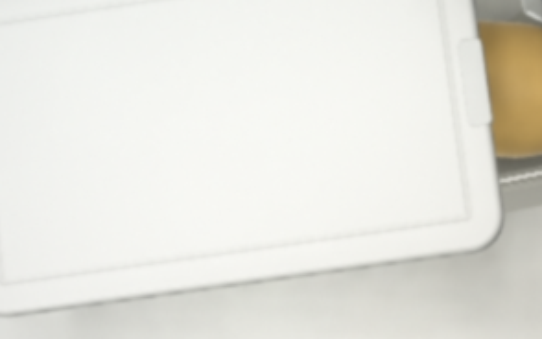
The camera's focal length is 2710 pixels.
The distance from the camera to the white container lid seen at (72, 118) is 5 feet.
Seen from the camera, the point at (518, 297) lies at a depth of 6 feet.
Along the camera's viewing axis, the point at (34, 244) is 5 feet out.
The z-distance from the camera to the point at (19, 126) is 5 feet.
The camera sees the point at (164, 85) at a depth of 5 feet.
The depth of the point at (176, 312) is 6 feet.
